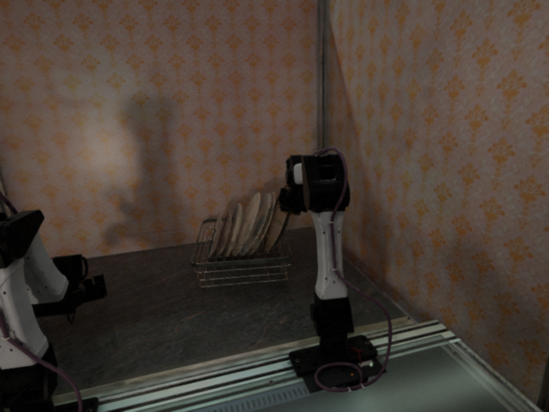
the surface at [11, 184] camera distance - 122.2 cm.
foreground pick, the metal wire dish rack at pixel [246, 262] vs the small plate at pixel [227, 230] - The metal wire dish rack.
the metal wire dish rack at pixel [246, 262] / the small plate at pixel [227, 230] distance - 20.7 cm.
